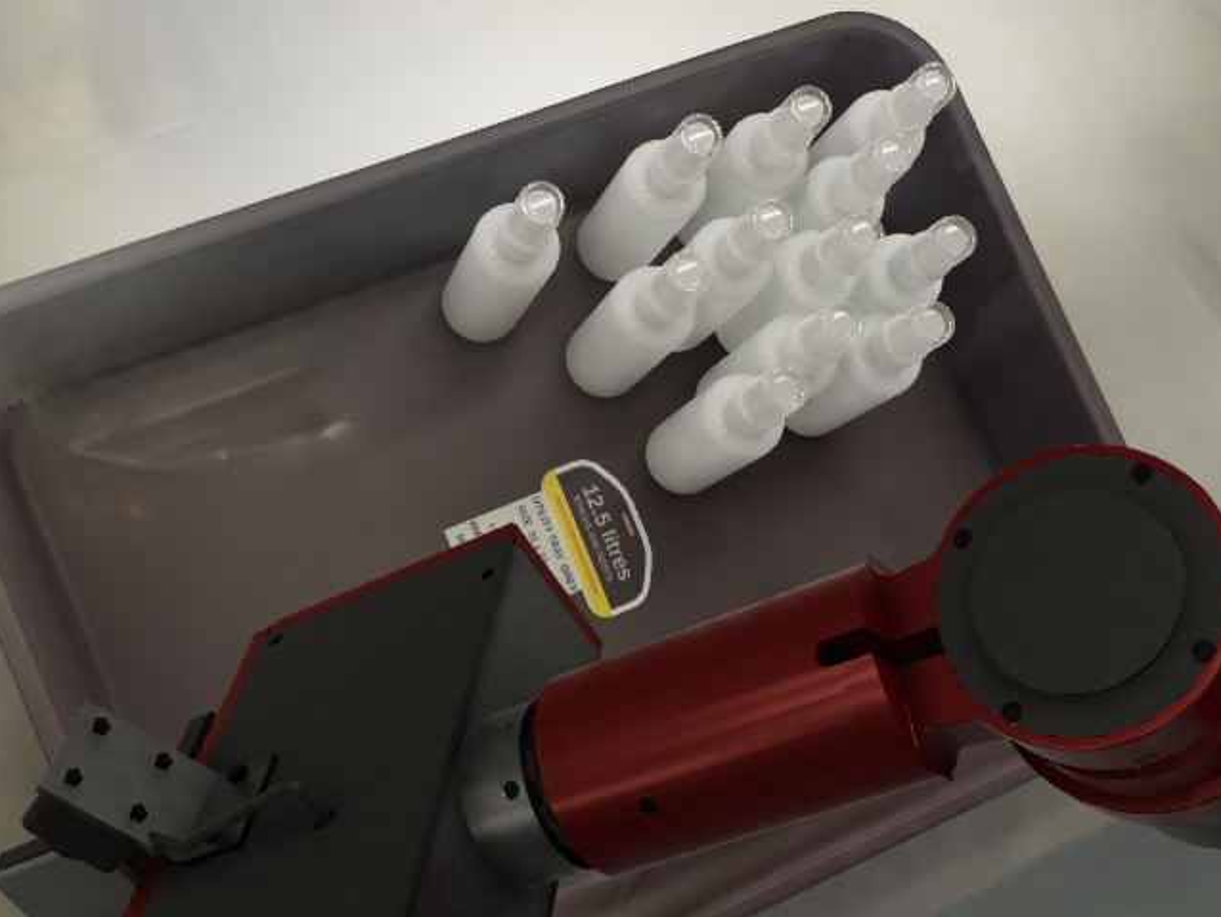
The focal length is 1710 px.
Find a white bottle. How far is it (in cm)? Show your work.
Position in the image: (607, 347)
Opposite edges: (599, 304), (658, 363)
Apparent size = sqrt((658 - 599)^2 + (363 - 304)^2) = 83 px
Physical size ≈ 3.8 cm
Distance from the camera = focal length * physical size / apparent size = 1710 * 3.8 / 83 = 78.3 cm
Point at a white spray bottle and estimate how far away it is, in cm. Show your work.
Position in the image: (467, 305)
Opposite edges: (461, 252), (532, 298)
Apparent size = sqrt((532 - 461)^2 + (298 - 252)^2) = 85 px
Physical size ≈ 3.9 cm
Distance from the camera = focal length * physical size / apparent size = 1710 * 3.9 / 85 = 78.5 cm
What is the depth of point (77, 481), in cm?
78.7
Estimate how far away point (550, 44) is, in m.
0.881
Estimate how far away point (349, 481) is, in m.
0.815
